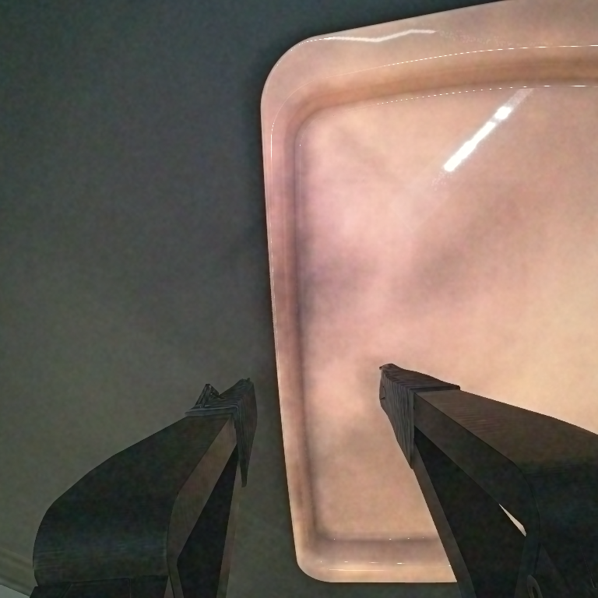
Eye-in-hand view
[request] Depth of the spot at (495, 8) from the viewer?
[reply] 11.6 cm
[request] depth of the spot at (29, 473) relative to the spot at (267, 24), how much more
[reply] 6.5 cm
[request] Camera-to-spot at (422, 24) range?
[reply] 11.6 cm
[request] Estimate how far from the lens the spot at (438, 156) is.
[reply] 14.0 cm
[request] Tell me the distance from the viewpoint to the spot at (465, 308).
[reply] 16.3 cm
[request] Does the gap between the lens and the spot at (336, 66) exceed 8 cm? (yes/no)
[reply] yes
